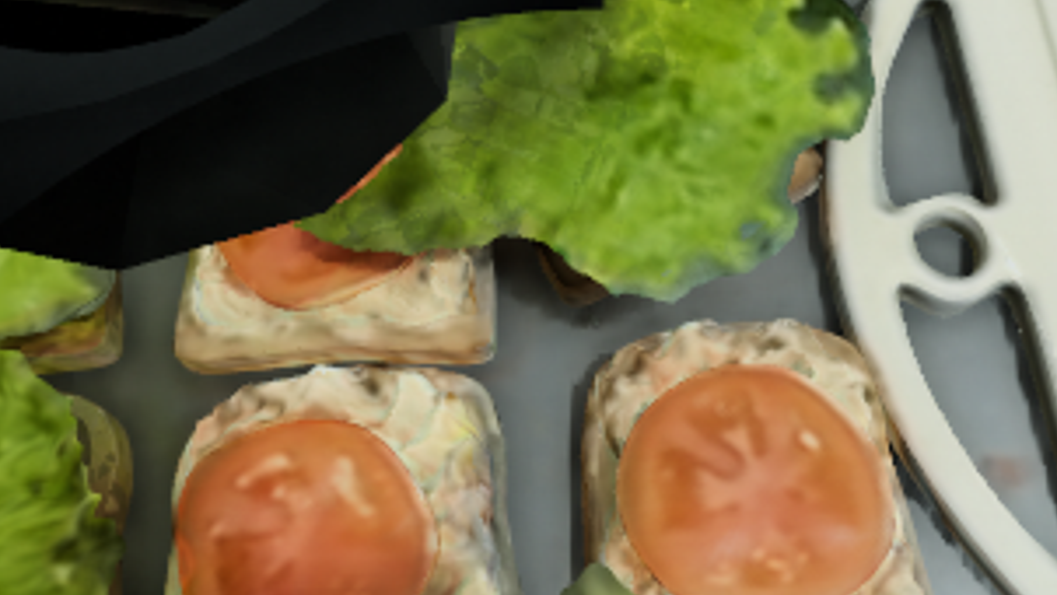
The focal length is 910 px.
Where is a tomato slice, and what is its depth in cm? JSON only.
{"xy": [792, 533], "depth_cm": 21.6}
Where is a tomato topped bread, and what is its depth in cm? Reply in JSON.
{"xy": [229, 337], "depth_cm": 25.3}
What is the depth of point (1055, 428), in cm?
25.1
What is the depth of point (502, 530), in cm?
23.3
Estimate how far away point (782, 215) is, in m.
0.235
